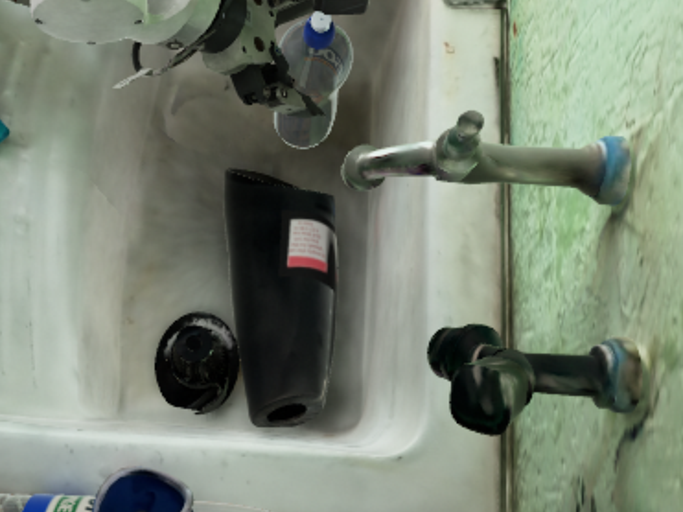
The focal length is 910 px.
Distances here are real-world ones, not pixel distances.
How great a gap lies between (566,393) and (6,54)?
48.9 centimetres

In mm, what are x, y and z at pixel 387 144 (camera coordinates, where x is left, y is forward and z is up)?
(-37, 798, 96)

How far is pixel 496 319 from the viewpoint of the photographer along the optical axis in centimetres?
60.8

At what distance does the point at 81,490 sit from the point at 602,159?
353mm

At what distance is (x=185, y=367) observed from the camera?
0.814 meters

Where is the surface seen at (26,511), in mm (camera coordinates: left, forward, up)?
(180, 509, -147)

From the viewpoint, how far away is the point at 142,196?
88.6 cm

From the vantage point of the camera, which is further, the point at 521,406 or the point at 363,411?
the point at 363,411

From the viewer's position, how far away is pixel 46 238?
2.212 feet

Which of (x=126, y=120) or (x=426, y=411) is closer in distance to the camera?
(x=426, y=411)

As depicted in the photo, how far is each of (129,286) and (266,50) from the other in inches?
11.33

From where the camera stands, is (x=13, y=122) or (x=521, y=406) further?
(x=13, y=122)

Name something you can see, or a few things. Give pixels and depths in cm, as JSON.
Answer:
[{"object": "black container", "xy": [280, 231], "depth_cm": 79.9}, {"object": "grey metal wall tap", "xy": [612, 177], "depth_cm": 43.4}, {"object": "black wall tap", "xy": [619, 358], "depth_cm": 40.8}]

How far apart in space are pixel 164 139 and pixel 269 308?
225 mm

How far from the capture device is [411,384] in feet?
2.088

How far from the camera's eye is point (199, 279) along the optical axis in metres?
0.878

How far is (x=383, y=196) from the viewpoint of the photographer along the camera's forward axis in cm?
80.0

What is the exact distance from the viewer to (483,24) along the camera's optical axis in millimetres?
652
